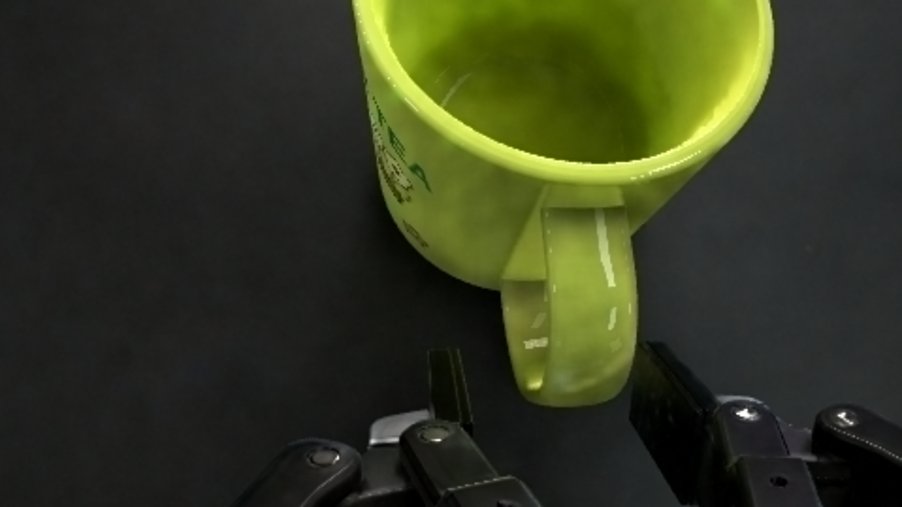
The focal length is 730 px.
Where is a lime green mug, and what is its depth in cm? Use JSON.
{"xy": [612, 0], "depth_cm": 18.2}
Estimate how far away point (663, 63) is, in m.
0.179
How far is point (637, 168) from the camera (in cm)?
12.1
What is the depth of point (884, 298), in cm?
21.0
